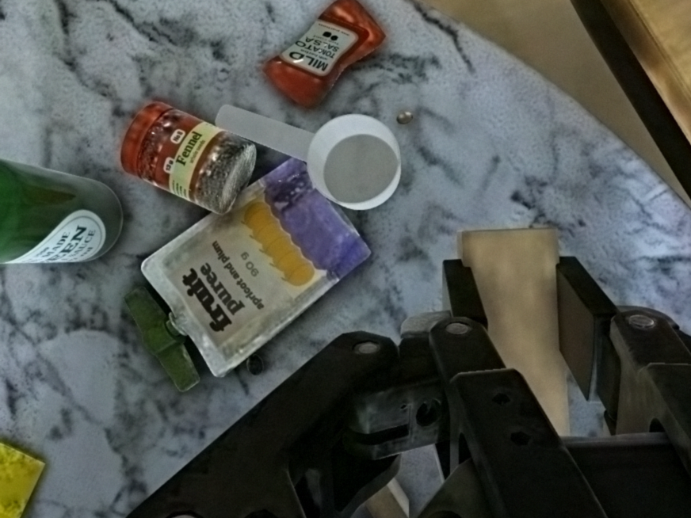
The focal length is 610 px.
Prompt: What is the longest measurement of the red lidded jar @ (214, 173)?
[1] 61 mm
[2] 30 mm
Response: [1] 61 mm

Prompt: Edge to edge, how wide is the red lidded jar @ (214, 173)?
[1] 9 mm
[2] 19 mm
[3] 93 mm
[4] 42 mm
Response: [4] 42 mm

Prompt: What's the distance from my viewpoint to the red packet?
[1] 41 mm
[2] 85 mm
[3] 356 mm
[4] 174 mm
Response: [3] 356 mm

